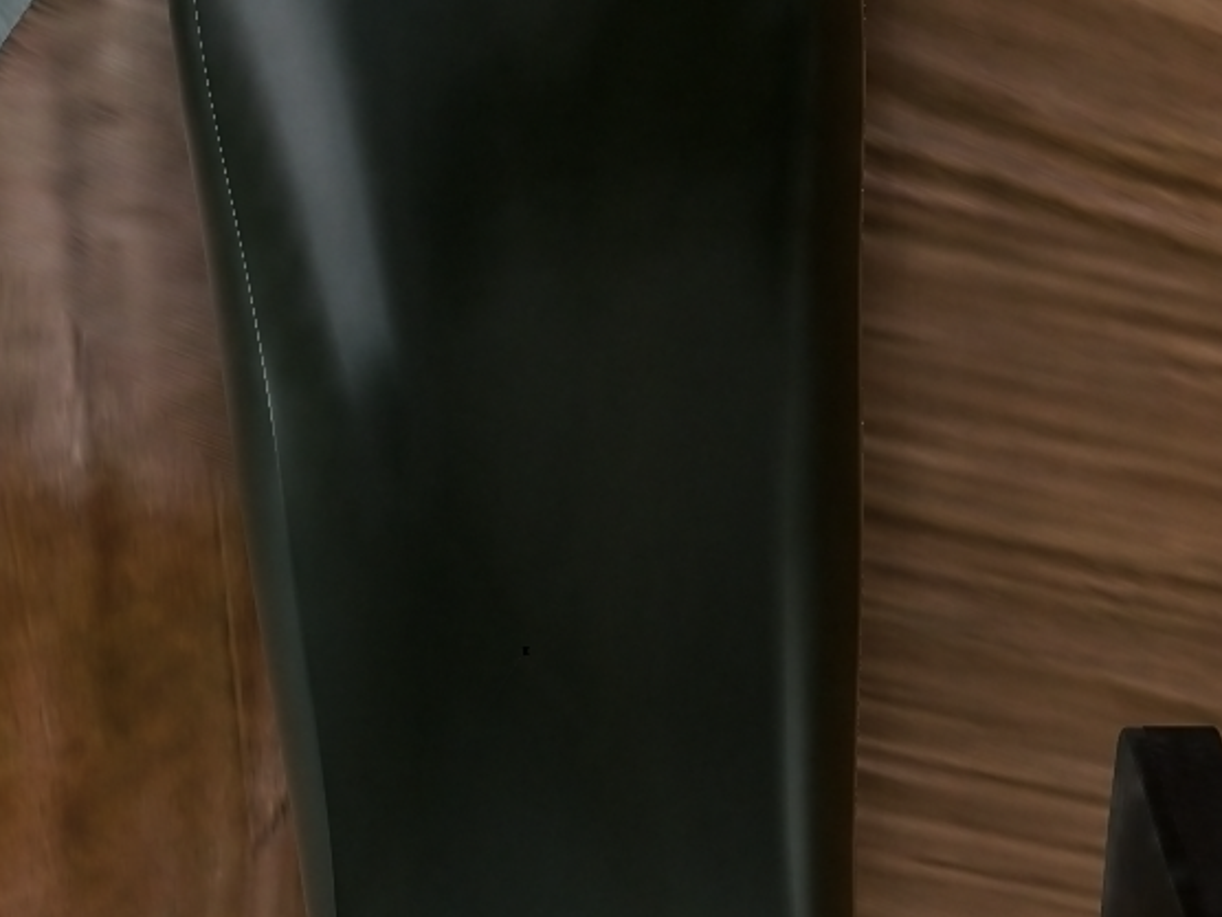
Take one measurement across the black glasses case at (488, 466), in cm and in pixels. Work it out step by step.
True size: about 6.1 cm
Edges: (235, 466), (863, 466)
Size in pixels = 863 - 235 = 628 px
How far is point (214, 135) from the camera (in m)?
0.21
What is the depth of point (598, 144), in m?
0.20
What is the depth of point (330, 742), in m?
0.24
